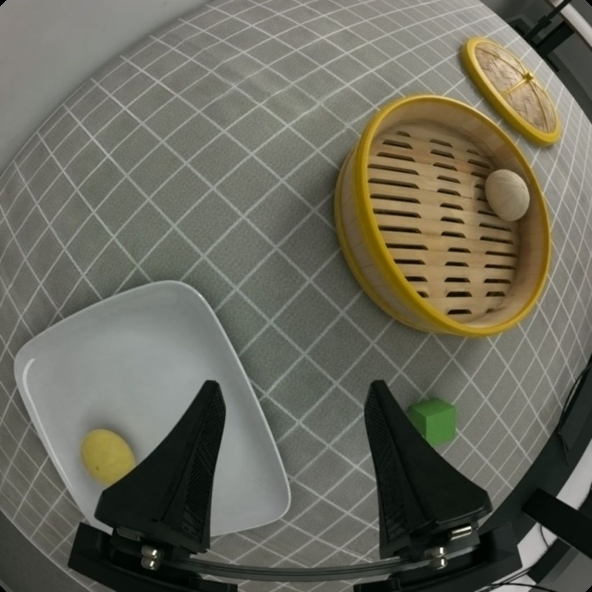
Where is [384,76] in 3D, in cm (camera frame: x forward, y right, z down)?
(25.6, 10.4, -26.0)

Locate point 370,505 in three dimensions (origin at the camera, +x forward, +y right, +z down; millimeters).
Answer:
(237, 78, 221)

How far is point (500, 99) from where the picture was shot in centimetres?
25.7

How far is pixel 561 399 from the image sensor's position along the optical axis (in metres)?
0.274

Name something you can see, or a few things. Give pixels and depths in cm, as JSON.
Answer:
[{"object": "bamboo steamer basket", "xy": [480, 318], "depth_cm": 22.8}, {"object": "white steamed bun", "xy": [504, 188], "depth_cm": 20.5}, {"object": "bamboo steamer lid", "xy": [526, 97], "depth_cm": 25.1}, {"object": "yellow steamed bun", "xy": [100, 454], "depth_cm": 17.0}]

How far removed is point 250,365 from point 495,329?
20.2 cm

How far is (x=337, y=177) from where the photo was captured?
24.3 centimetres

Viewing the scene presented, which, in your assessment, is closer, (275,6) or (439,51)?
(275,6)

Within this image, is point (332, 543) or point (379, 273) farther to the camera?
point (332, 543)

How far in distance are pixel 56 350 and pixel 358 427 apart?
0.292 meters

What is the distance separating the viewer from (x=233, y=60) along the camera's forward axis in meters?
0.236

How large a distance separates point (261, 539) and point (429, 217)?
0.362 meters

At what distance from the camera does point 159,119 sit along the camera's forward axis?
0.226 m

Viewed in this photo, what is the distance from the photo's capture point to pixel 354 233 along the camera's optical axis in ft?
0.684

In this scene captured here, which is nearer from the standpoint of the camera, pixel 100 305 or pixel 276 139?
pixel 100 305

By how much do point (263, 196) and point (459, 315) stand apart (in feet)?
0.663

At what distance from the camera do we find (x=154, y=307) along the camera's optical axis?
0.209m

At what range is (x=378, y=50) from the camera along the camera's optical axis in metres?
0.258
